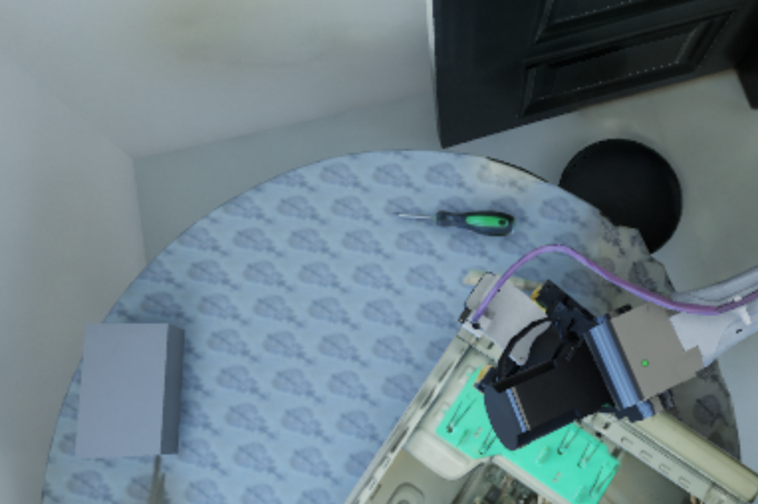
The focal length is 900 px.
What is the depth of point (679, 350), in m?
0.699
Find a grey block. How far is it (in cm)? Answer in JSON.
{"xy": [133, 354], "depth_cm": 105.3}
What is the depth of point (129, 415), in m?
1.037
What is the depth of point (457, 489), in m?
1.085
